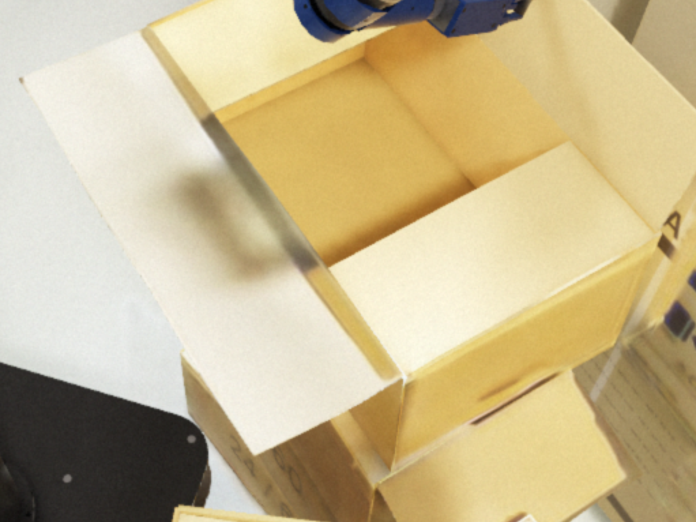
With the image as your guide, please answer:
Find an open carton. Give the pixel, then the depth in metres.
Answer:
[330, 241], 1.565 metres

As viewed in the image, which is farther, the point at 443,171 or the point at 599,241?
the point at 443,171

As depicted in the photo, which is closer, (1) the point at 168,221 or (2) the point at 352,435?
(1) the point at 168,221

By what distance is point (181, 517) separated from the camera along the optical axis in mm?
835

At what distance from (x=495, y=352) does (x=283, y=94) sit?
57.6 centimetres

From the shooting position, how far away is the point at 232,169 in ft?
4.281

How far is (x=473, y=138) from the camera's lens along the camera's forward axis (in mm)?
1563

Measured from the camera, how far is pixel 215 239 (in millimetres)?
1249

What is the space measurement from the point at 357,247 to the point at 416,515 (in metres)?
0.360

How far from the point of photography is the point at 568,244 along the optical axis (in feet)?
4.247

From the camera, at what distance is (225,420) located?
202.1 centimetres

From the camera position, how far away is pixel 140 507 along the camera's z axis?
1.736m

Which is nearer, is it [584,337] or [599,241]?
[599,241]

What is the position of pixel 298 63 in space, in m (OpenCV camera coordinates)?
(-0.057, -0.230, 1.408)

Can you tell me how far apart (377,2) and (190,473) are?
957 mm

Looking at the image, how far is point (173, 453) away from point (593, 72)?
859mm

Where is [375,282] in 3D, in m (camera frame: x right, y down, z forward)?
(0.028, 0.023, 1.257)

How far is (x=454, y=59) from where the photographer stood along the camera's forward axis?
4.953ft
